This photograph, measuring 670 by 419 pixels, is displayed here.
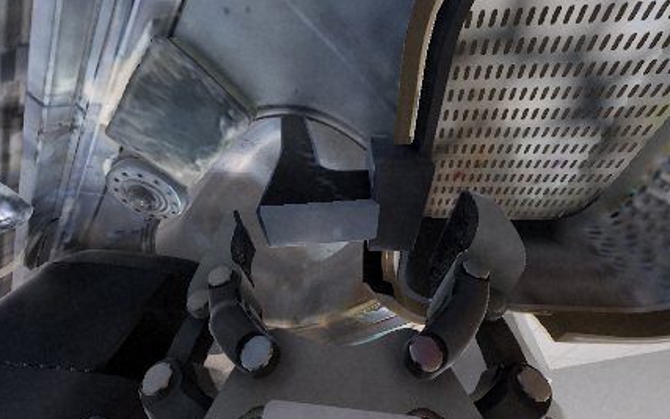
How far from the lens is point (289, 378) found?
0.059m

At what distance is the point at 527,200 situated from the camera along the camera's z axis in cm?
22.7

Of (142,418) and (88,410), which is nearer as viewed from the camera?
(88,410)

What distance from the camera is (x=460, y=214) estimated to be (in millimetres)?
92

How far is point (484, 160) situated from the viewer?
0.208 metres

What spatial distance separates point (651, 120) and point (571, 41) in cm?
9.9

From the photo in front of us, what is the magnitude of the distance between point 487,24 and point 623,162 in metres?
0.176

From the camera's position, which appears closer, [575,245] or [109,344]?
[575,245]

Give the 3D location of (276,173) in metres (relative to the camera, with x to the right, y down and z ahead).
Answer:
(-0.033, -0.019, 0.135)

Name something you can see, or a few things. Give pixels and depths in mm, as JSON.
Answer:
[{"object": "air fryer basket", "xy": [600, 259], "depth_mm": 201}, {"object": "scouring sponge", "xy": [160, 126], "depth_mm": 216}]

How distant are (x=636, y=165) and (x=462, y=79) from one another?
6.96 inches

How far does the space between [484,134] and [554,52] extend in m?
0.061

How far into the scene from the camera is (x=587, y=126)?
180mm

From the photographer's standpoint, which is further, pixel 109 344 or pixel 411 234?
pixel 109 344

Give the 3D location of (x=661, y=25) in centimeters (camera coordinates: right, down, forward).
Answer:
(20.2, -11.2, 14.3)

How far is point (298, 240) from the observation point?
4.83 inches

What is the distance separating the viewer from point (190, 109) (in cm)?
20.4

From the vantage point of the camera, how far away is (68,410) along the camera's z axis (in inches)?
8.14
